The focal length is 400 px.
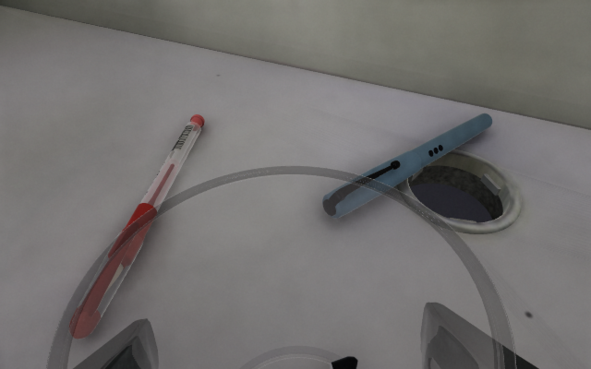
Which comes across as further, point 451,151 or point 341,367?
point 451,151

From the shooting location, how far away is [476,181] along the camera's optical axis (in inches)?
9.94

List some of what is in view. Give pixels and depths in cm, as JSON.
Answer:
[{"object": "blue pen", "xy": [443, 142], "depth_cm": 23.5}, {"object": "clear red pen", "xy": [193, 129], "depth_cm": 24.6}, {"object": "beige cable hole grommet", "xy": [486, 171], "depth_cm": 24.2}]

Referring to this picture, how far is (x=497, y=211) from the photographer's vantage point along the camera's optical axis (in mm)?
241

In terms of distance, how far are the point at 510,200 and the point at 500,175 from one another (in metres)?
0.02

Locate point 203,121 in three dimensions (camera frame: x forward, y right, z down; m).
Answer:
(0.257, -0.060, -0.041)

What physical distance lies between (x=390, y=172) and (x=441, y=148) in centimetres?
4.5

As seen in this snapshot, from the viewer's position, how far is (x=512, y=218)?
0.21 m

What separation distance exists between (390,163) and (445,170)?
6.5 centimetres

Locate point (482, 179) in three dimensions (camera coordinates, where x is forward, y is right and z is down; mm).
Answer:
(243, 114, -3)

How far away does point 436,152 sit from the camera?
0.23 metres

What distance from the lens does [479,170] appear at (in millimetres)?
245

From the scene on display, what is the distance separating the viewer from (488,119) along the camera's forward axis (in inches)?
10.23

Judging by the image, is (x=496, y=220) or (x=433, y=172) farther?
(x=433, y=172)

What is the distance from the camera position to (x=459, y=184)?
0.26m

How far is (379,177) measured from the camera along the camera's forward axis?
20.6cm

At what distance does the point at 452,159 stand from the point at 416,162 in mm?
43

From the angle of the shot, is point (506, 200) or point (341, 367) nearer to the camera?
point (341, 367)
